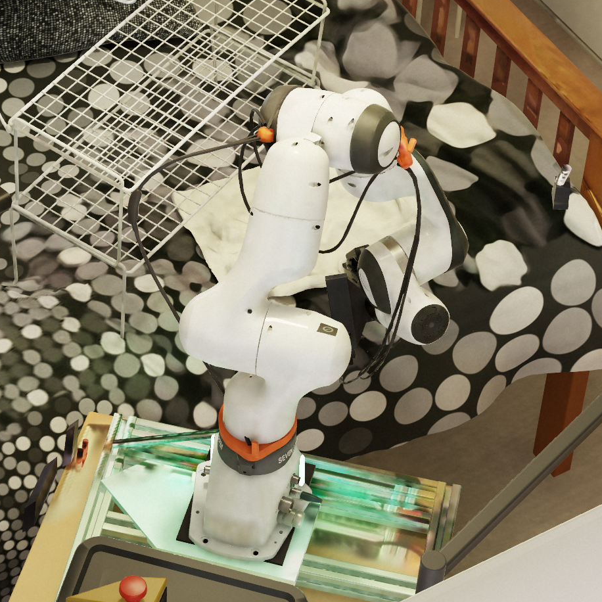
(1) If I'm looking through this camera, how far away is the white wire shelf rack at (32, 216)? Give it in m. Digits only.
Solution: 4.30
(2) Can you estimate how far the point at (36, 54) is from the white wire shelf rack at (32, 216)? Give it in m. Digits only.
Solution: 0.56
(3) Measure the point at (291, 183) to the point at (365, 94), straight line. Give it in m. Digits only.
Solution: 0.25
(4) I need to know: is the point at (587, 244) nearer the camera than the point at (365, 94) is? (yes/no)
Solution: no
(5) Need to know the nearer one: the point at (298, 94) or the point at (509, 117).
Solution: point at (298, 94)
(6) Using depth, how far is the point at (509, 117) from the point at (587, 244)? Give it in m. Digits only.
Solution: 0.27
